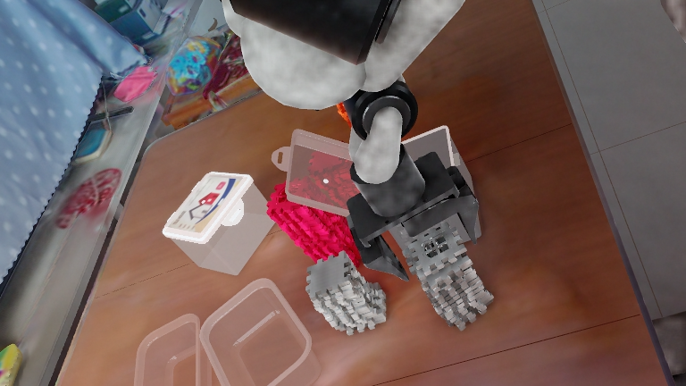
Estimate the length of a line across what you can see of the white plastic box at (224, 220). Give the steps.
True span ≈ 12.8 cm
Edges: (190, 193), (257, 247)
Span in the image = √((257 - 190)² + (247 - 193)²) = 86 px
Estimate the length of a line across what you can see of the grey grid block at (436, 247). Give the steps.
True span ≈ 5.4 cm
Edges: (413, 259), (460, 236)
Span in the image = √((460 - 413)² + (259 - 236)²) = 52 px
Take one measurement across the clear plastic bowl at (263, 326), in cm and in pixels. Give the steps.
True span ≈ 11.3 cm
Edges: (218, 377), (300, 320)
Span in the image = √((300 - 218)² + (377 - 320)²) = 100 px
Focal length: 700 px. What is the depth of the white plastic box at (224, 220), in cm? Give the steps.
Depth = focal length · true span / span in the image = 700 · 12.8 / 86 = 104.2 cm
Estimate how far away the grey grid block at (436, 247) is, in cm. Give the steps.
Depth = focal length · true span / span in the image = 700 · 5.4 / 52 = 72.7 cm
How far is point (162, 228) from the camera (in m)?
1.194
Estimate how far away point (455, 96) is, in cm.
104.6
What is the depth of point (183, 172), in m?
1.300
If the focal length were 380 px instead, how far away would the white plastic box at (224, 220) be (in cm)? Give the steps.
Depth = focal length · true span / span in the image = 380 · 12.8 / 86 = 56.6 cm
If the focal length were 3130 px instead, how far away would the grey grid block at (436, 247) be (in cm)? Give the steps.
Depth = focal length · true span / span in the image = 3130 · 5.4 / 52 = 325.0 cm
